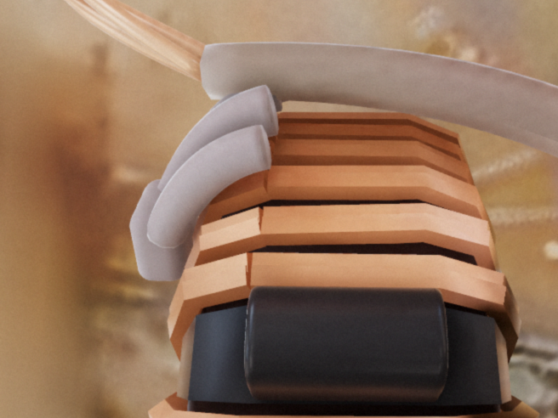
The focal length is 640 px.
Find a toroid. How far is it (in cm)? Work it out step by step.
Pixel: (304, 268)
Edges: (168, 330), (516, 301)
Apparent span = sqrt((516 - 168)^2 + (330 - 301)^2) = 349 px
True span: about 4.4 cm
Depth = focal length * true span / apparent span = 640 * 4.4 / 349 = 8.1 cm
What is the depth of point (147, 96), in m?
0.231
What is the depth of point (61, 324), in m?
0.262
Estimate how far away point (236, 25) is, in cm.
22.0
